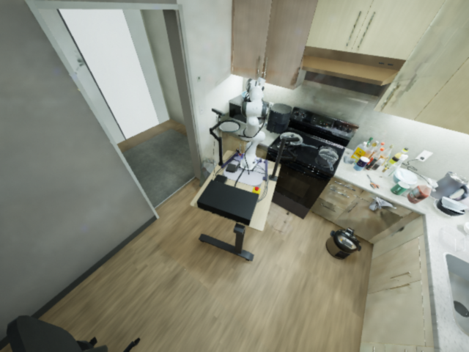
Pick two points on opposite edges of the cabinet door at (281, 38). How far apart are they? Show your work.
Real size: about 39.8 cm
Edges: (267, 35), (305, 45)
Size in pixels = sqrt((305 - 267)^2 + (45 - 35)^2) = 39 px
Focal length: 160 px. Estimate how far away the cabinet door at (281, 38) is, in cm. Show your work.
Distance = focal length * real size / size in pixels = 160 * 39.8 / 39 = 163.3 cm
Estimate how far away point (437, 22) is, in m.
1.066
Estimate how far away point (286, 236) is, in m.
2.156
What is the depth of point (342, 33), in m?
1.342
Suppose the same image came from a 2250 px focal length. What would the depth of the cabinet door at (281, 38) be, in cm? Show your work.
Distance = focal length * real size / size in pixels = 2250 * 39.8 / 39 = 2296.2 cm
